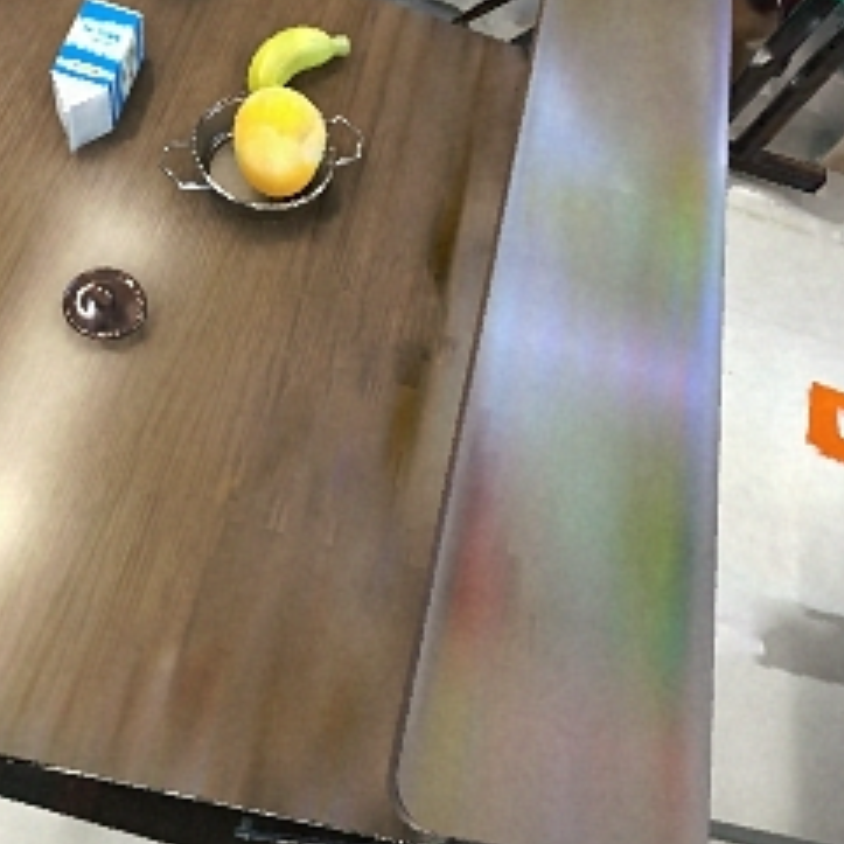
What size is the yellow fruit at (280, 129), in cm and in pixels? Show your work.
Real size ~ 6.9 cm
Edges: (280, 88), (280, 195)
Size in the image = 195 - 88 = 107 px
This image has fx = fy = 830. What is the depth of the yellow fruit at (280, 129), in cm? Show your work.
Depth = focal length * real size / size in the image = 830 * 6.9 / 107 = 53.5 cm
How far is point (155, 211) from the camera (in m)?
0.573
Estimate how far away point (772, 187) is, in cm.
175.4
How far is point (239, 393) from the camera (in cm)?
53.0
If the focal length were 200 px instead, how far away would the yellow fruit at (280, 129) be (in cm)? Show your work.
Depth = focal length * real size / size in the image = 200 * 6.9 / 107 = 12.9 cm
